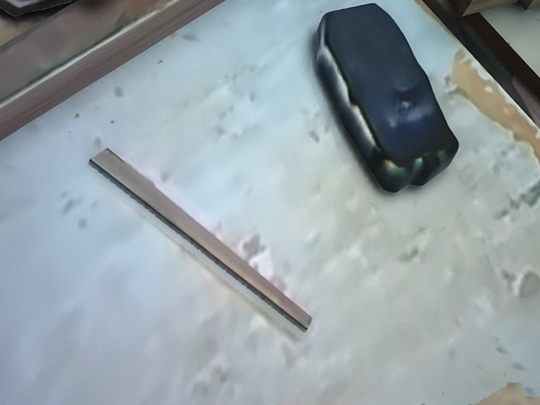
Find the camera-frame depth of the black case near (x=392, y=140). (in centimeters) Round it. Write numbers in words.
One hundred seventeen centimetres
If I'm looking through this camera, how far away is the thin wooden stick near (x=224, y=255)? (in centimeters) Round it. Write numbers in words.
One hundred thirteen centimetres
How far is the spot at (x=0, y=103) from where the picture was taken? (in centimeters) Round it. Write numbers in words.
One hundred eight centimetres
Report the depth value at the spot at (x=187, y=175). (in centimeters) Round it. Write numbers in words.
One hundred fifteen centimetres
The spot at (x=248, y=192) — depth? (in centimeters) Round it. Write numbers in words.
One hundred sixteen centimetres
